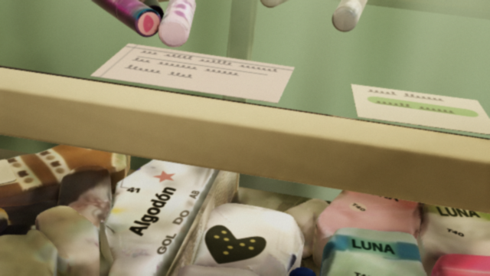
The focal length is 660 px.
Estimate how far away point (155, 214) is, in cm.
63.5
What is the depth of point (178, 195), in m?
0.660
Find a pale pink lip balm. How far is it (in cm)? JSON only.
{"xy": [176, 25], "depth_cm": 37.0}
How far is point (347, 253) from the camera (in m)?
0.549
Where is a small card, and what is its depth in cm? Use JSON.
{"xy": [408, 108], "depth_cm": 31.7}
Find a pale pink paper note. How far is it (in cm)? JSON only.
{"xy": [193, 66], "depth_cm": 34.5}
